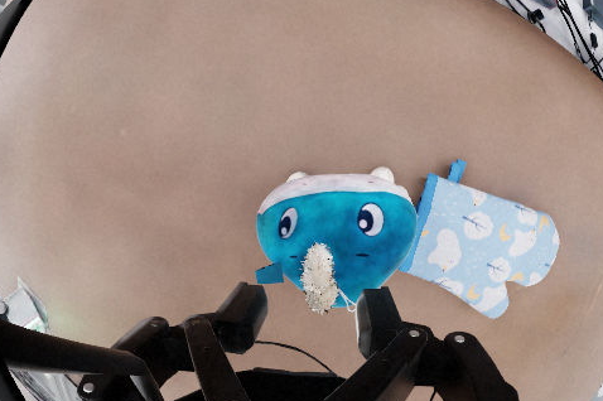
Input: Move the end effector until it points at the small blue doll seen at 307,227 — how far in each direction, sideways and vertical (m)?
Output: left: 0.007 meters / up: 0.038 meters
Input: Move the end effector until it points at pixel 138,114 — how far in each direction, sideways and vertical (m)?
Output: left: 0.302 meters / up: 0.179 meters
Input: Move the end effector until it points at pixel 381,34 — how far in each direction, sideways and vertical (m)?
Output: right: 0.079 meters / up: 0.274 meters
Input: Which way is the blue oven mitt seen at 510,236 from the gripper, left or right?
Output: right
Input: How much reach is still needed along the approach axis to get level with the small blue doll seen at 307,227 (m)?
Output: about 0.032 meters
